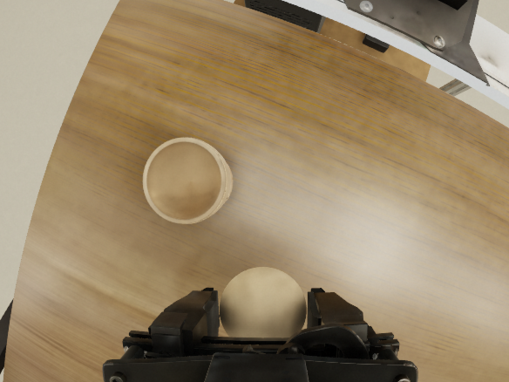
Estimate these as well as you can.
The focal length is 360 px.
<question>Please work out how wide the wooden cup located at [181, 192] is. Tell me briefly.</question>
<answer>Measured across, the wooden cup located at [181, 192] comes to 47 millimetres.</answer>
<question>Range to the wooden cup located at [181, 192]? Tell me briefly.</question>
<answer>Looking through the camera, the wooden cup located at [181, 192] is about 207 millimetres away.</answer>
